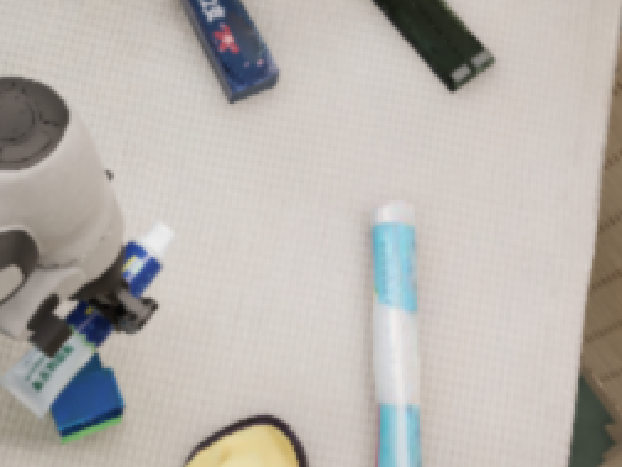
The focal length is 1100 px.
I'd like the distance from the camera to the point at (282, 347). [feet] ~3.8 feet.
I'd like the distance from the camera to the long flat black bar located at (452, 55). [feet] ~4.2 feet.
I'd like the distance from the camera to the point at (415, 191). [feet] ~4.0 feet.
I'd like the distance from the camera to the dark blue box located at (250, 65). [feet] ~3.9 feet.
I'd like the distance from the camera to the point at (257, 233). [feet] ~3.9 feet.
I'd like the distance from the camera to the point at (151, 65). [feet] ~4.0 feet.
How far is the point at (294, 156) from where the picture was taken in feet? ~4.0 feet.
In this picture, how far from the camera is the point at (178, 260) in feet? ~3.8 feet.
